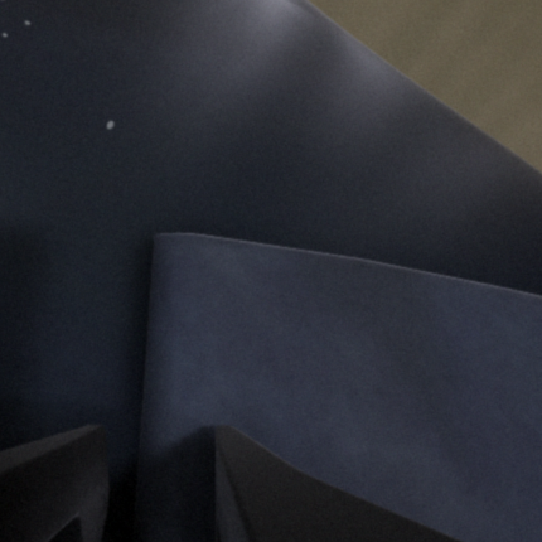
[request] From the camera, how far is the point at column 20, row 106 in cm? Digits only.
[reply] 10.9
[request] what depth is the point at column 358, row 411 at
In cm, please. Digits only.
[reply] 8.7
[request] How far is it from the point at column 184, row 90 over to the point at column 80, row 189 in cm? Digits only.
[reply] 5.8
